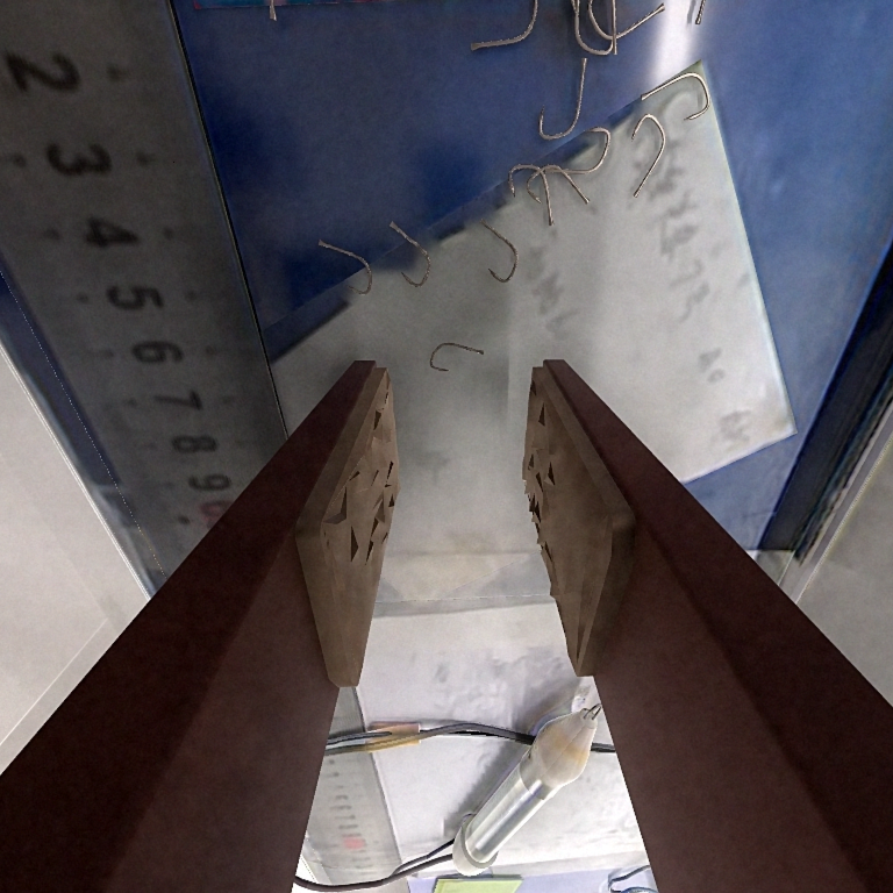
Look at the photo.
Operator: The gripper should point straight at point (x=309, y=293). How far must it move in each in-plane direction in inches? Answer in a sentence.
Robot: The horizontal and vertical correction to target point (x=309, y=293) is 1.1 in to the left and 0.8 in up.
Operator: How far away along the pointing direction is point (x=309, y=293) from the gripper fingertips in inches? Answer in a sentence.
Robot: Along the tool axis, point (x=309, y=293) sits beyond the tool tip by 0.7 in.
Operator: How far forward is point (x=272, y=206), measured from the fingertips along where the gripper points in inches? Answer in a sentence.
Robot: Measured along the approach axis, the fingertips are short of point (x=272, y=206) by 0.7 in.
